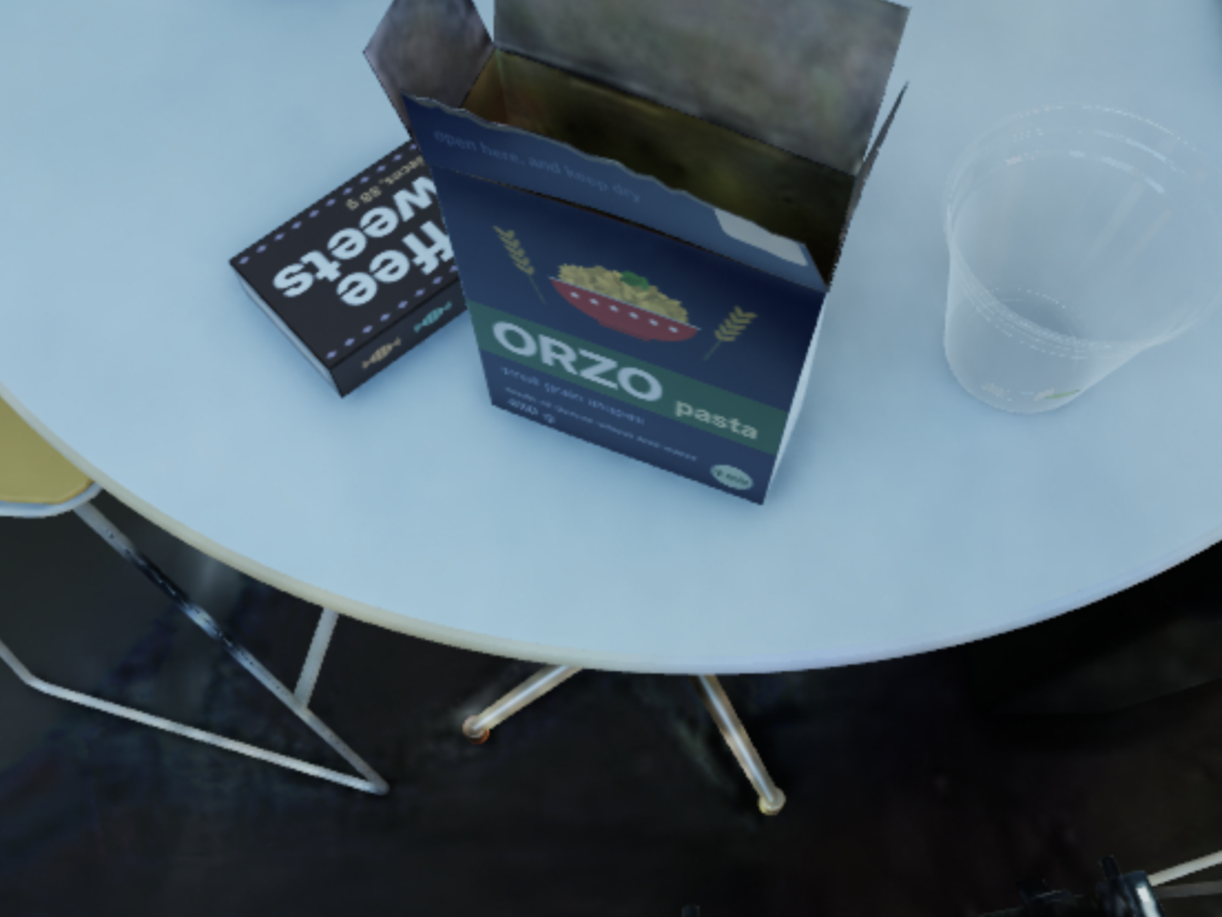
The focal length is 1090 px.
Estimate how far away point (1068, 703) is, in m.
1.344
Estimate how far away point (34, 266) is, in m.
0.432
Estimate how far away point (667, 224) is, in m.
0.275
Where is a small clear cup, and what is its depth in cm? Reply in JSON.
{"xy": [1150, 240], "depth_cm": 37.8}
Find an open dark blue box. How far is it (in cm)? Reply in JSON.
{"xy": [607, 317], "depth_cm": 32.3}
